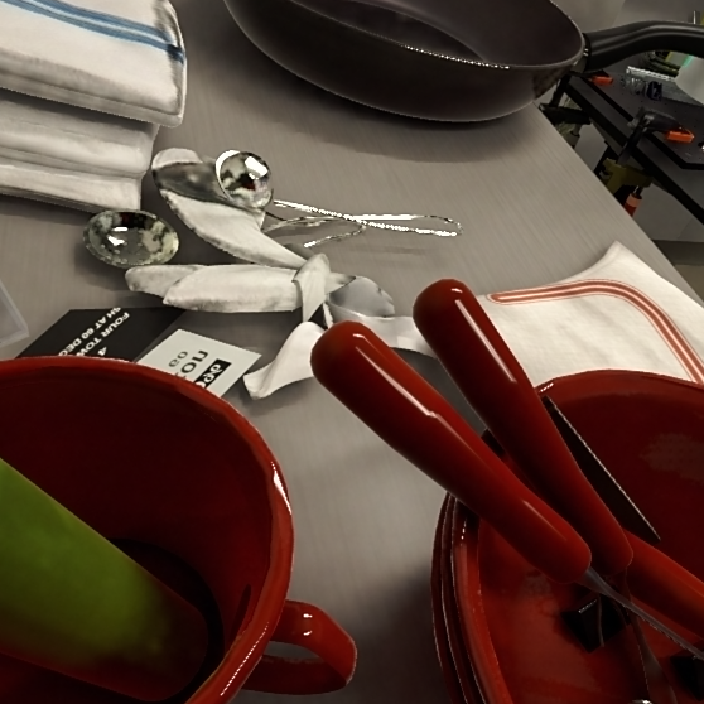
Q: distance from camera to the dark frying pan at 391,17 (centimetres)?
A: 59.9
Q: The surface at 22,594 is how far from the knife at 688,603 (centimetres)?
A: 17.5
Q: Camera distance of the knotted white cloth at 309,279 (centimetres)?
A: 26.6
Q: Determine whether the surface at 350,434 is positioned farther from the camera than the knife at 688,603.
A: yes
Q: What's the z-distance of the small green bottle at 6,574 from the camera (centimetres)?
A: 10.4
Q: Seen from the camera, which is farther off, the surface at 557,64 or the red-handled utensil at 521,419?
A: surface at 557,64
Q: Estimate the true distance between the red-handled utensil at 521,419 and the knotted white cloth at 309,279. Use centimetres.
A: 14.0
